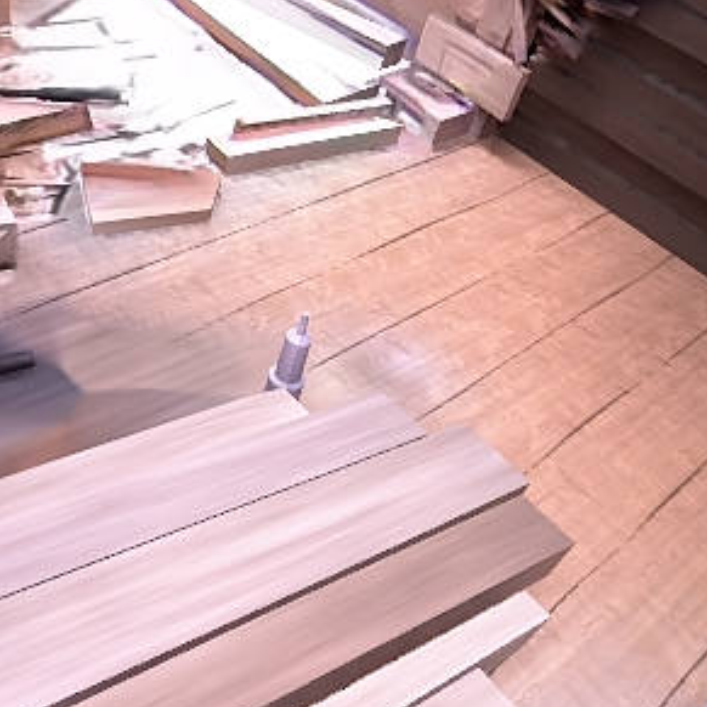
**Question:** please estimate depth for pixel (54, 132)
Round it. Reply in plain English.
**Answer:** That's 1.8 m.

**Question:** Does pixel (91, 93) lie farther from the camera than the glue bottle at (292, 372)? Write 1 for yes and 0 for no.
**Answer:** 1

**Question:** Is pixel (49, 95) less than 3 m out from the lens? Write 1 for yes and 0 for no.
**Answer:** 1

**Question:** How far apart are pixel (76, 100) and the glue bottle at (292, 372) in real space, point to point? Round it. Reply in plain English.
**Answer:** My estimate is 0.9 m.

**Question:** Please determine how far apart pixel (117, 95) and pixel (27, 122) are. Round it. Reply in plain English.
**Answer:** Estimated: 0.2 m.

